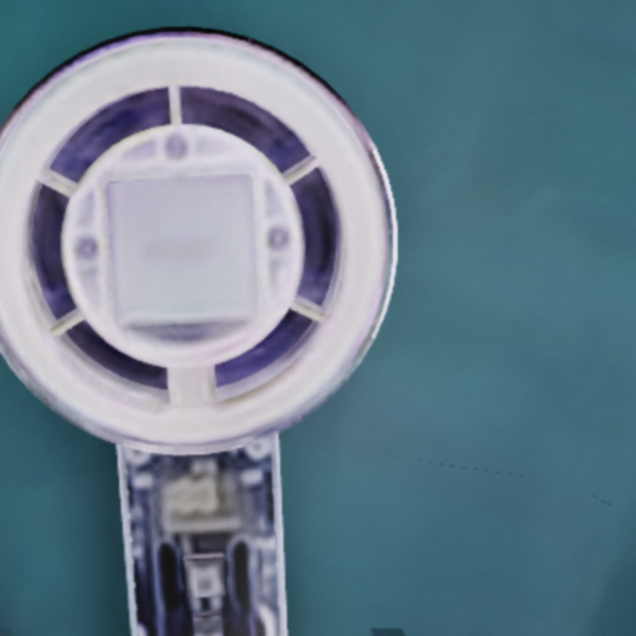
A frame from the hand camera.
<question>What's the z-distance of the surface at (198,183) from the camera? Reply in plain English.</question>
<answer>It's 0.150 m away.</answer>
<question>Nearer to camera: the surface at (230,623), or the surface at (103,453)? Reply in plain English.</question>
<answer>The surface at (230,623), it seems.</answer>
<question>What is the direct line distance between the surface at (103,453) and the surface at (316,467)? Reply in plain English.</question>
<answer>Around 0.040 m.</answer>
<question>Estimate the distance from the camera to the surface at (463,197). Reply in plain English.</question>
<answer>Around 0.213 m.</answer>
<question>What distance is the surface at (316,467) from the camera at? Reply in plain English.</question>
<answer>Its depth is about 0.213 m.</answer>
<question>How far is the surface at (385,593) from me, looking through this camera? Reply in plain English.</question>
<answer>It's 0.216 m away.</answer>
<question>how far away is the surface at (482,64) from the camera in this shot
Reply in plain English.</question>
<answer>The surface at (482,64) sits about 0.212 m away.</answer>
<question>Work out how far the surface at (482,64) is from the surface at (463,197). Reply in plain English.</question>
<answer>Estimated: 0.024 m.</answer>
